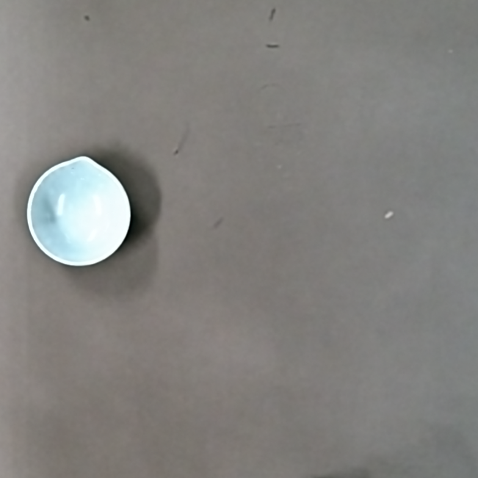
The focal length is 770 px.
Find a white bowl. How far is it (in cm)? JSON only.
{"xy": [60, 215], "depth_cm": 51.8}
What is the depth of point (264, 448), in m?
0.55
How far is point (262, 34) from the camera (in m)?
0.49
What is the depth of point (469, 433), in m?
0.54
